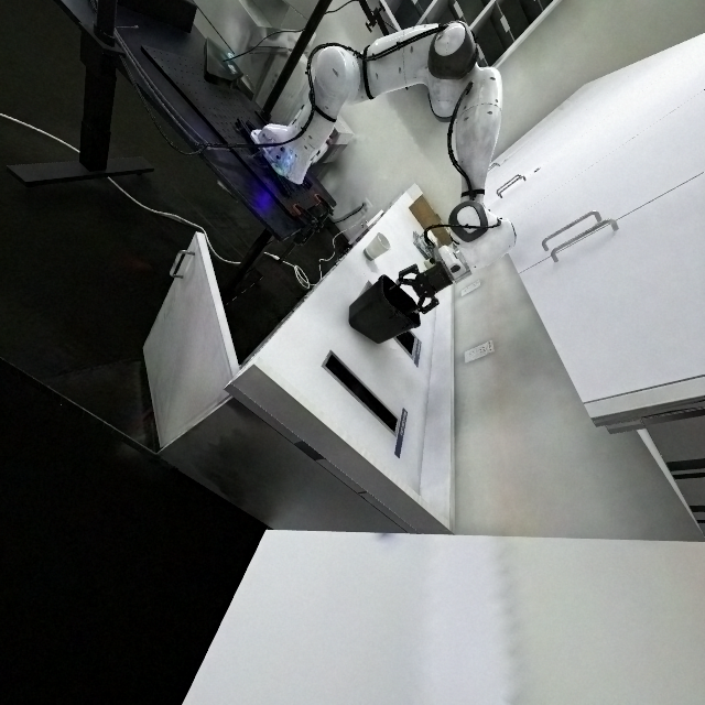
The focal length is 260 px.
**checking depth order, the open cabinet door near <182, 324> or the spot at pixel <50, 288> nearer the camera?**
open cabinet door near <182, 324>

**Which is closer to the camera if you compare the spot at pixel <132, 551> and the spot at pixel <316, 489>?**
spot at pixel <316, 489>

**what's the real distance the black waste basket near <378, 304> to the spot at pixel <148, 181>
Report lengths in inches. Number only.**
67.8

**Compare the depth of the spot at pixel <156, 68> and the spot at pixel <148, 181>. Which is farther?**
spot at pixel <148, 181>

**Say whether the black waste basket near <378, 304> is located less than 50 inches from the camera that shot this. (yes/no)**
yes

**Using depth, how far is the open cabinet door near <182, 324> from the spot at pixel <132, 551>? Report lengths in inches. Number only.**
32.4

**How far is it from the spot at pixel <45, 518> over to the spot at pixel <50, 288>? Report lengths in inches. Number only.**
32.9

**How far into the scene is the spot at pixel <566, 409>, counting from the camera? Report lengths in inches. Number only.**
25.3

